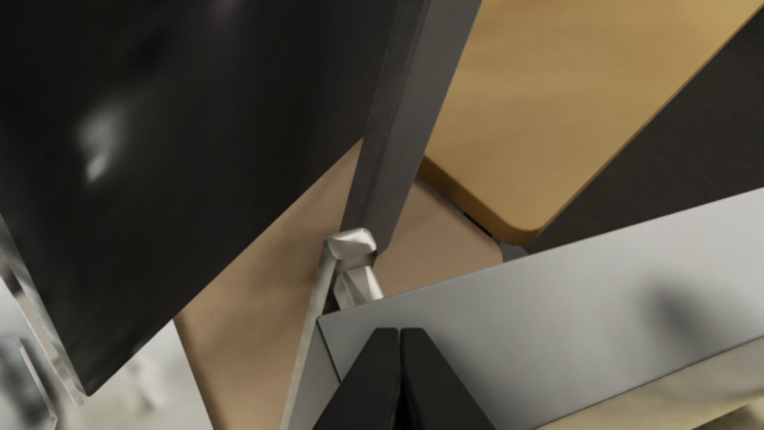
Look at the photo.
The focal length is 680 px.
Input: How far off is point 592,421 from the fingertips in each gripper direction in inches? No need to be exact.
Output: Right: 2 in / down: 1 in / forward: 1 in.
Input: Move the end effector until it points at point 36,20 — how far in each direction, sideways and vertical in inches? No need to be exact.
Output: Left: 4 in / up: 1 in.
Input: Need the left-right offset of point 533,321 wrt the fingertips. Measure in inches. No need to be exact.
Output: Right: 1 in.
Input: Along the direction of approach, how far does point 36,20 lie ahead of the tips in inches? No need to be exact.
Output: ~4 in.
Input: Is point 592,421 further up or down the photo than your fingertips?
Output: Down.
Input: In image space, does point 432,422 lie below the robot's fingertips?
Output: Yes.
